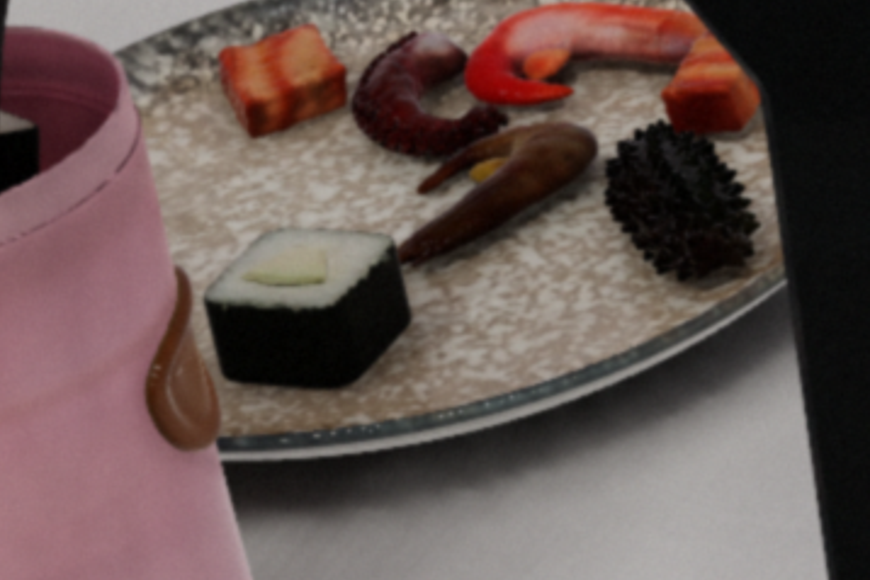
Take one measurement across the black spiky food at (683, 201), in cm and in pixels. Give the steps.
Real size ≈ 3.0 cm
Edges: (634, 242), (726, 167)
Apparent size = √((726 − 634)² + (242 − 167)²) = 119 px
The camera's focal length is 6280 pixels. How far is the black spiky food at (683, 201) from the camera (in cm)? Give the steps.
Distance = focal length × real size / apparent size = 6280 × 3.0 / 119 = 158.3 cm
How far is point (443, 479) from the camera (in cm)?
155.4
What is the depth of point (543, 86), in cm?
169.5
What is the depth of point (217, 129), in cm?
173.2
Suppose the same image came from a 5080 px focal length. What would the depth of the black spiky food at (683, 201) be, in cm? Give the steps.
Distance = focal length × real size / apparent size = 5080 × 3.0 / 119 = 128.1 cm
